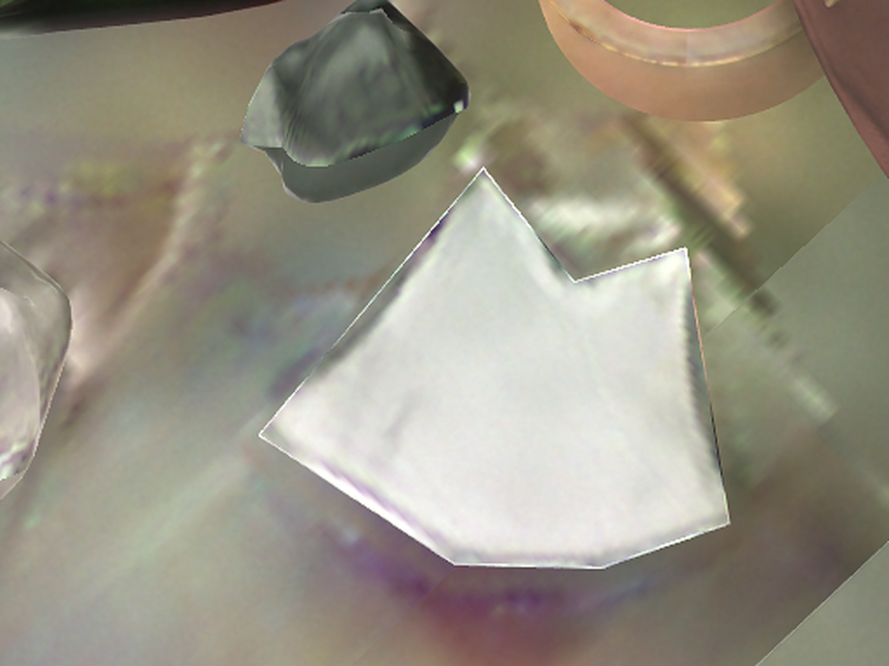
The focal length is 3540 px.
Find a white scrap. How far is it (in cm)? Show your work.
Pixel: (525, 413)
Edge pixels: (384, 284), (728, 511)
Span in pixels = sqrt((728 - 384)^2 + (511 - 284)^2) = 412 px
Physical span: about 11.9 cm
Distance = focal length * physical span / span in pixels = 3540 * 11.9 / 412 = 102.2 cm
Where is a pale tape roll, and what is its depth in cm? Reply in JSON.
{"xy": [702, 59], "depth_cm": 96.9}
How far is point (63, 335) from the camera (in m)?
1.008
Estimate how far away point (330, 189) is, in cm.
100.5
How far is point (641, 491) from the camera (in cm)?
98.2
